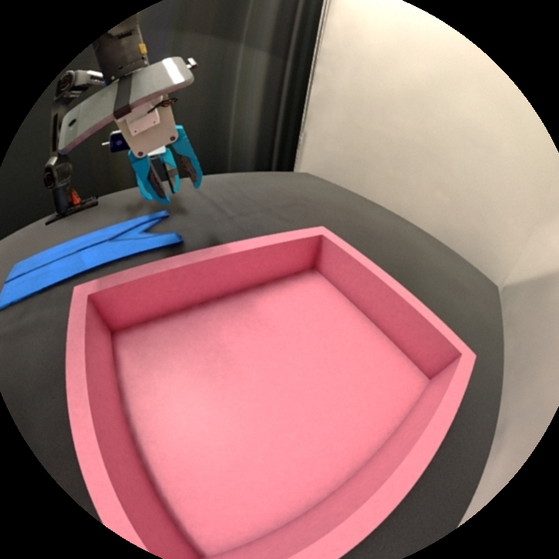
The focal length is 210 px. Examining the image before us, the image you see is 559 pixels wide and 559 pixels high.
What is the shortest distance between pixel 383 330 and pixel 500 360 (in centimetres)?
31.8

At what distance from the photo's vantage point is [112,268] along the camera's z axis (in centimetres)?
27.2

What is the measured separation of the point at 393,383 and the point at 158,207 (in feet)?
1.982

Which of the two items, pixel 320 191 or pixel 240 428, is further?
pixel 320 191

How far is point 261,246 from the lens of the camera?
10.00 inches

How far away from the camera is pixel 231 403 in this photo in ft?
0.542

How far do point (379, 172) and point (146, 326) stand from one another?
94.3cm

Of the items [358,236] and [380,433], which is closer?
[380,433]

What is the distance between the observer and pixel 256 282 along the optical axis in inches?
11.40

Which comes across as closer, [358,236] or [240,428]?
[240,428]

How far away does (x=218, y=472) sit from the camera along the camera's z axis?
0.114 meters

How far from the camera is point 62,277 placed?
0.220m

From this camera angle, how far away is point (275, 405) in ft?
0.560

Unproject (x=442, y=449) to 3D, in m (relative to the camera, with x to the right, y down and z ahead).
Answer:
(0.186, 0.196, 0.130)

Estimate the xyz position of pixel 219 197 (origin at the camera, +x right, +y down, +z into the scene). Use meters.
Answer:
(-0.173, -0.234, 0.551)

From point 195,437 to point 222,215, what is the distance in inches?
17.10

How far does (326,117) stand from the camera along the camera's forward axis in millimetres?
806
